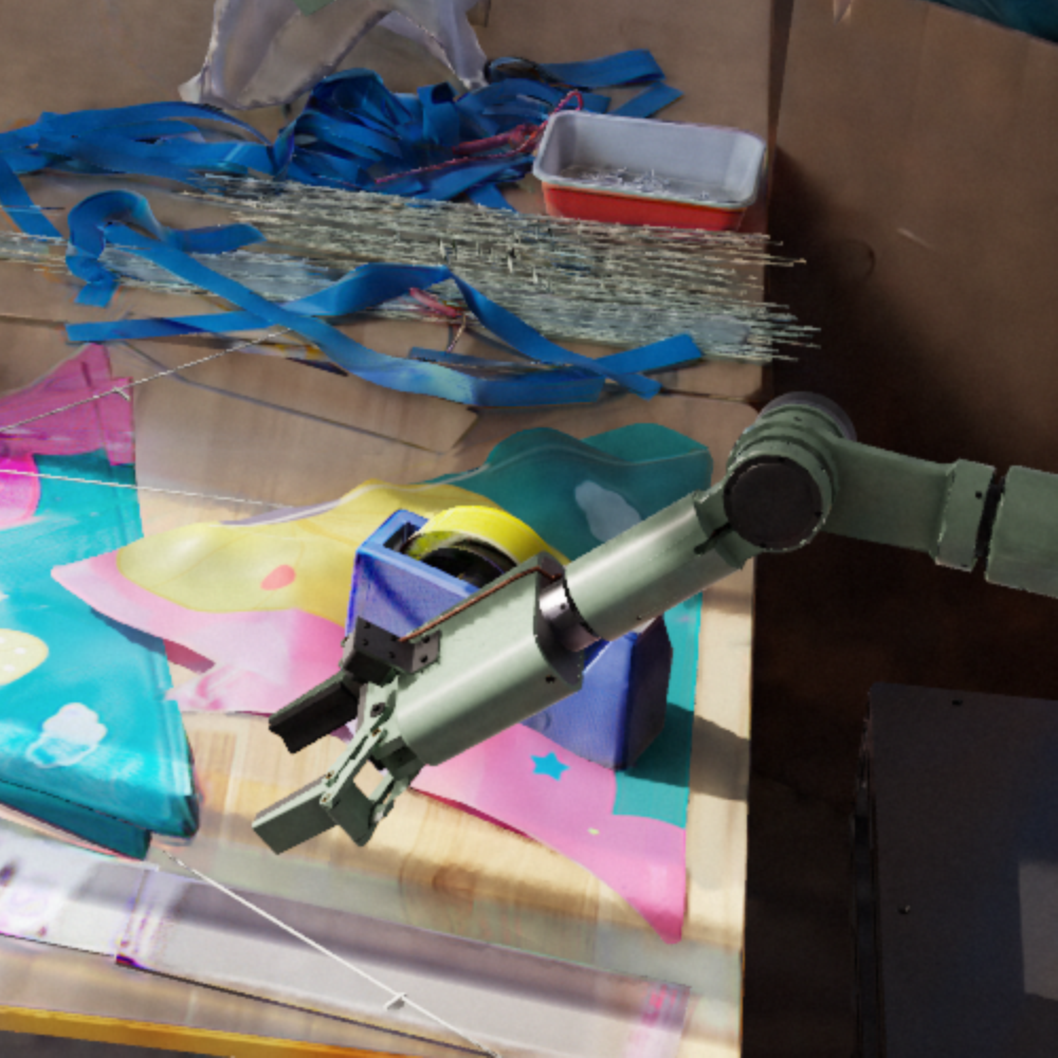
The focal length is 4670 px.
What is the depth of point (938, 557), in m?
2.41
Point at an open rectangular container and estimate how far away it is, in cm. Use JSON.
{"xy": [714, 170], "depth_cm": 361.7}
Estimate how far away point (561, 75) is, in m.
3.77
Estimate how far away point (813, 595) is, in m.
3.73
